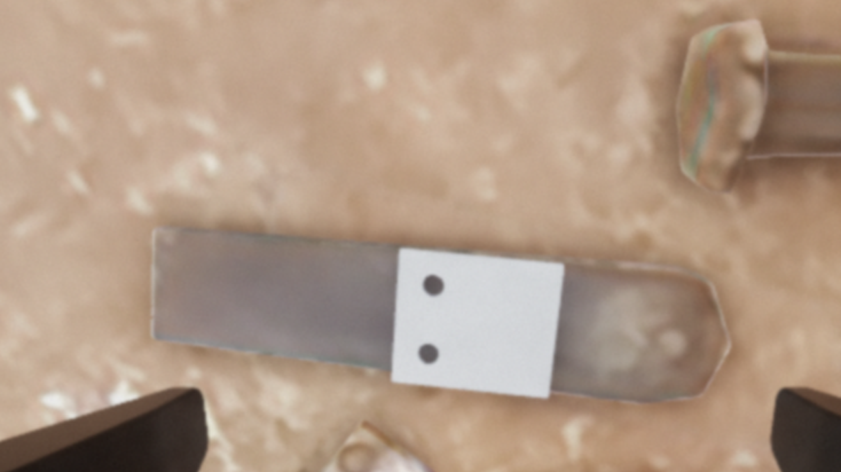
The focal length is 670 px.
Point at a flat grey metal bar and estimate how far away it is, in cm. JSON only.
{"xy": [600, 323], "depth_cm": 17.5}
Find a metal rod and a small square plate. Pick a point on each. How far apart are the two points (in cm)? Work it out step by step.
Metal rod: at (758, 100), depth ≈ 13.0 cm
Small square plate: at (478, 314), depth ≈ 17.4 cm
Gap across the image ≈ 7.0 cm
Depth gap = 17.4 − 13.0 = 4.4 cm
Total distance = √(gap across the image² + depth gap²) = √(7.0² + 4.4²) = 8.3 cm
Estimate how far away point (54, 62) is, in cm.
17.2
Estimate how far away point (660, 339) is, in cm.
17.5
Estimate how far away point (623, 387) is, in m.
0.179
